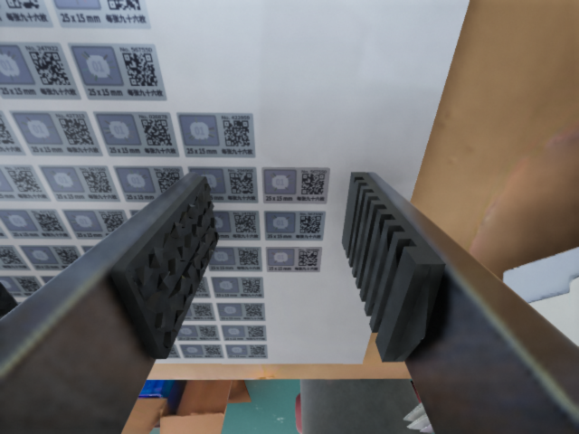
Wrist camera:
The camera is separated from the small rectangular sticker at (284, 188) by 90 mm.
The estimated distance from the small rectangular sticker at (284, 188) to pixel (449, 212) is 71 mm.
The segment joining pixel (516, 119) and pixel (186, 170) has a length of 118 mm.
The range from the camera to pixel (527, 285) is 85 mm.
